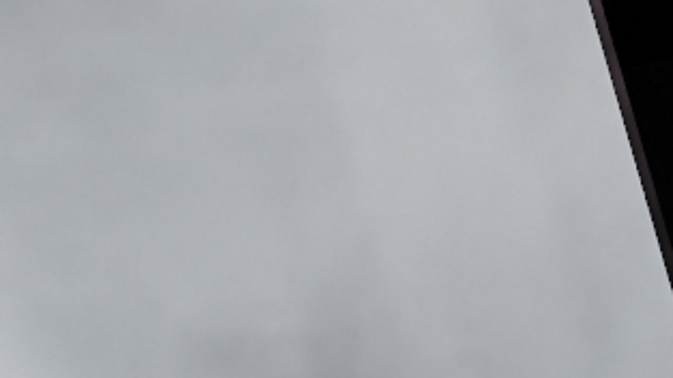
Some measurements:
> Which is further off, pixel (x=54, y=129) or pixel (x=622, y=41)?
pixel (x=622, y=41)
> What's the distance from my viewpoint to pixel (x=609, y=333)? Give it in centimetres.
approximately 15.0 cm
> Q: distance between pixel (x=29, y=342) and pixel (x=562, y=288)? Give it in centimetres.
approximately 12.8 cm
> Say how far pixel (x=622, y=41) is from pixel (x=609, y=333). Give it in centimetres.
approximately 40.6 cm
